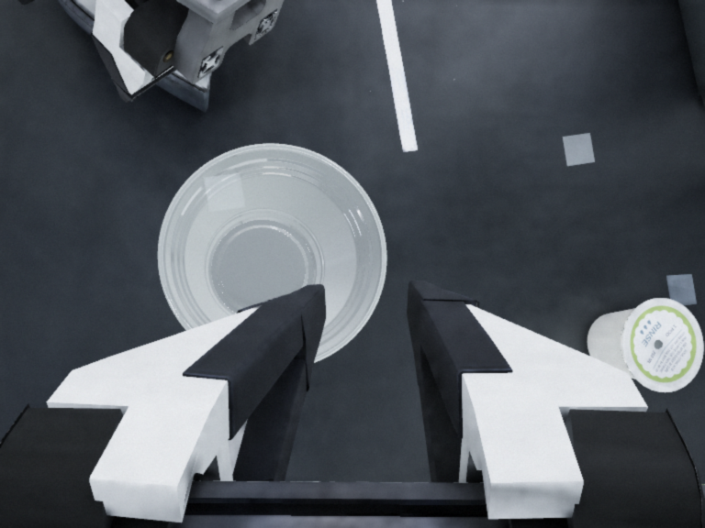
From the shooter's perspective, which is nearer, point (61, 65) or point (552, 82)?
point (61, 65)

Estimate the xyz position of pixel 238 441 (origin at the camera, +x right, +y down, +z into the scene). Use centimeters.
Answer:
(-2.4, 3.7, 12.8)

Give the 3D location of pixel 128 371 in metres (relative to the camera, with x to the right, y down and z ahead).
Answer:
(-0.034, 0.016, 0.093)

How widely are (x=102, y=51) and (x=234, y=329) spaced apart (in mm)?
152

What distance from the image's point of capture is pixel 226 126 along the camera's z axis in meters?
0.33

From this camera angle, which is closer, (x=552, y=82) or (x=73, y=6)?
(x=73, y=6)

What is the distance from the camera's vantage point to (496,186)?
36.3 cm

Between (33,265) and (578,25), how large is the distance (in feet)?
1.14

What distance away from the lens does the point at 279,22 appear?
34.3cm

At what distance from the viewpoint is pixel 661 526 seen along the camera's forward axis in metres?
0.07

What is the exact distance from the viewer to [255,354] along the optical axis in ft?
0.34

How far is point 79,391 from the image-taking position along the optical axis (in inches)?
3.49

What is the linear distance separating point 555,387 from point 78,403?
6.8cm

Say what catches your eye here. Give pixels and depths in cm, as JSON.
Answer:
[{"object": "white coffee capsule", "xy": [657, 335], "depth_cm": 33.0}]

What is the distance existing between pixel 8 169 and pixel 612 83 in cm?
35.3

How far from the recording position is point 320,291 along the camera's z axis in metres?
0.16

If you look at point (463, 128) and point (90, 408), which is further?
point (463, 128)

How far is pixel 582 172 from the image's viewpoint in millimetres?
377
